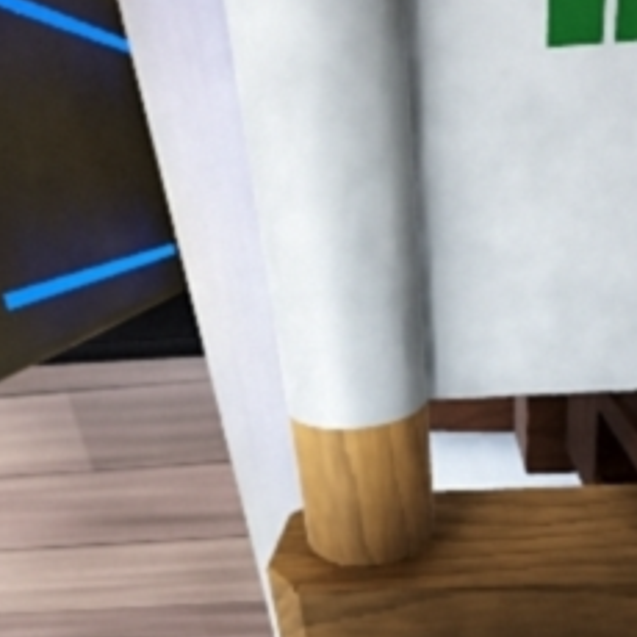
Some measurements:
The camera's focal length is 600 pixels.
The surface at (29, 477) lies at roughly 120.6 centimeters from the camera.
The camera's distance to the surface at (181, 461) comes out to 113.6 centimeters.
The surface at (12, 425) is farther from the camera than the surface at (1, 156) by 61.0 centimeters.
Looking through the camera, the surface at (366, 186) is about 5.6 centimeters away.
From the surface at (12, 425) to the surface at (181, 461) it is 30.9 centimeters.
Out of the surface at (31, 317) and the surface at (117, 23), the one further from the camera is the surface at (117, 23).
